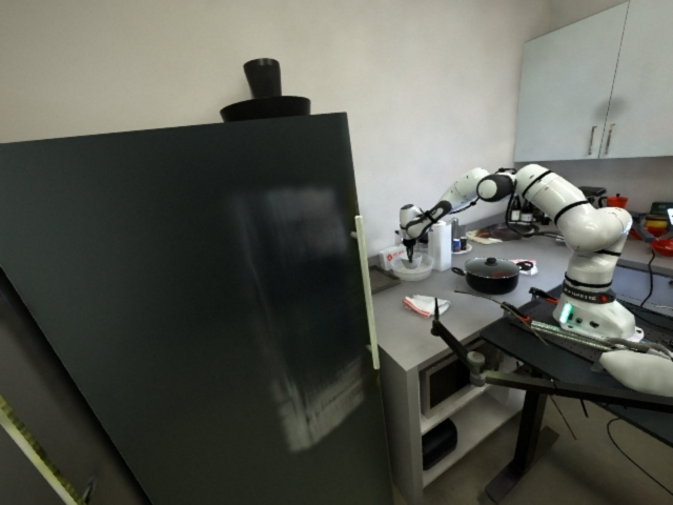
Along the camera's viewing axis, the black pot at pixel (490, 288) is 50 inches out.
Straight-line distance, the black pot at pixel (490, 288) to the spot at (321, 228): 39 inches.
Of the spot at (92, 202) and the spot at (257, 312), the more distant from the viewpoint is the spot at (257, 312).
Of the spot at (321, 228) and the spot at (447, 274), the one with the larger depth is the spot at (447, 274).
